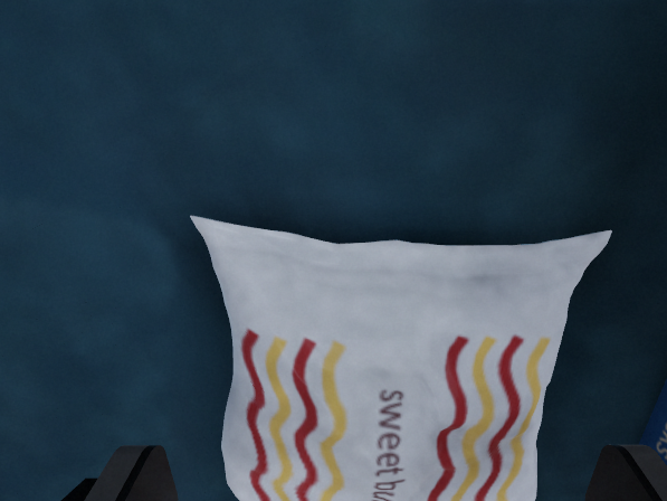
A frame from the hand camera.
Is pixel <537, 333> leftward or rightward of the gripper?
Looks like right.
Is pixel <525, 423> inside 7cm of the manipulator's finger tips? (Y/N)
Y
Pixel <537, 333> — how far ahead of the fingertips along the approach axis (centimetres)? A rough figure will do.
About 1cm, forward only.
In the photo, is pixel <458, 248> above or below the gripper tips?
Pixel <458, 248> appears above the gripper tips in the photo.
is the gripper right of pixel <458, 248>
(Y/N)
N
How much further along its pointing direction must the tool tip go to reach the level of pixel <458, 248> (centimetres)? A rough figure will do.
Estimated 2cm.
